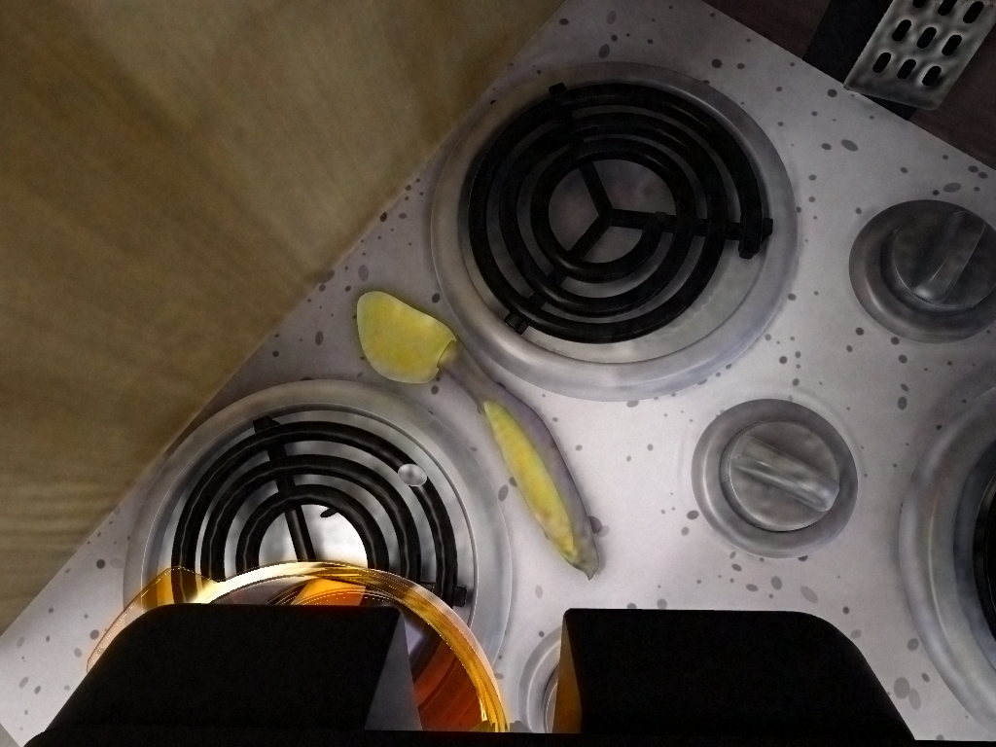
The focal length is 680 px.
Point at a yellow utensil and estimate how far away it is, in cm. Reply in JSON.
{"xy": [531, 448], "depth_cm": 23.7}
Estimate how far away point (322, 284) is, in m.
0.269
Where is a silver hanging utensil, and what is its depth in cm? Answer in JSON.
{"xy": [871, 82], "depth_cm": 22.5}
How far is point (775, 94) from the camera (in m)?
0.269
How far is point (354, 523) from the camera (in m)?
0.227
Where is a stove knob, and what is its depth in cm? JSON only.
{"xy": [919, 268], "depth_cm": 23.5}
